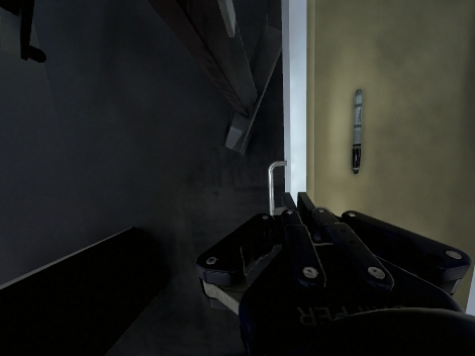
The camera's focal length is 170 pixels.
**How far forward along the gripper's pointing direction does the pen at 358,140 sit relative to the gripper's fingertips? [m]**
0.152 m.

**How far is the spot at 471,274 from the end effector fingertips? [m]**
0.424 m.

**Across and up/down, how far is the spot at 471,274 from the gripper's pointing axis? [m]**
Right: 0.366 m; down: 0.193 m.

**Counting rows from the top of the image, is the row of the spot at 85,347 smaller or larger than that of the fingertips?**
Larger.

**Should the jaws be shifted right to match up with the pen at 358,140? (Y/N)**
Y.

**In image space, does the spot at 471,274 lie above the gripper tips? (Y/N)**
N.

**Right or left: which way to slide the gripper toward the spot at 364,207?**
Right.

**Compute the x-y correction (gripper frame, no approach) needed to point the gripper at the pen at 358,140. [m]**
Right: 0.133 m; up: 0.042 m.

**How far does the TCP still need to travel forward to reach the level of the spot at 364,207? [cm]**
13.6 cm.

